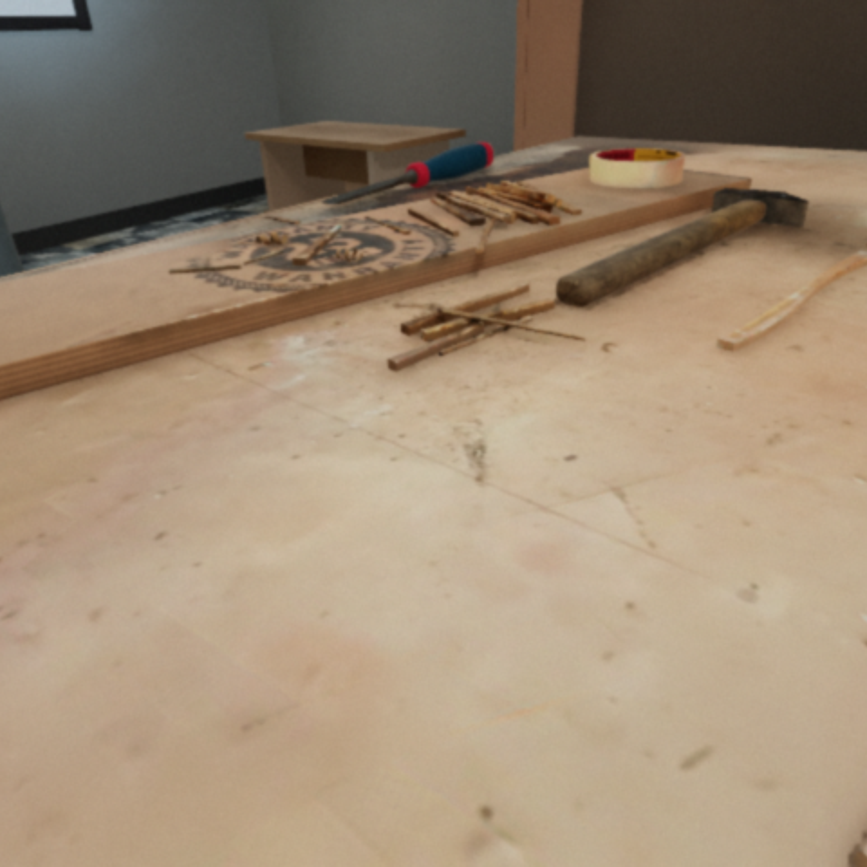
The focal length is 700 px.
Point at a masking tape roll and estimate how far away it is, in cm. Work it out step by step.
Pixel: (631, 172)
Edges: (588, 167), (682, 167)
Apparent size = 682 − 588 = 94 px
Real size ≈ 8.5 cm
Depth = focal length × real size ÷ apparent size = 700 × 8.5 ÷ 94 = 63.3 cm
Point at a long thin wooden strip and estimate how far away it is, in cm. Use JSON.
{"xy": [766, 320], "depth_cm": 38.7}
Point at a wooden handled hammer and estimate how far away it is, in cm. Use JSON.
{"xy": [663, 246], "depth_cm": 47.6}
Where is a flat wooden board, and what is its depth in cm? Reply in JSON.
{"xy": [42, 316], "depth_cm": 40.3}
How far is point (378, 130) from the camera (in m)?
1.968
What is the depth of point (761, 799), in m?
0.156
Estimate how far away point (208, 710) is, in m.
0.183
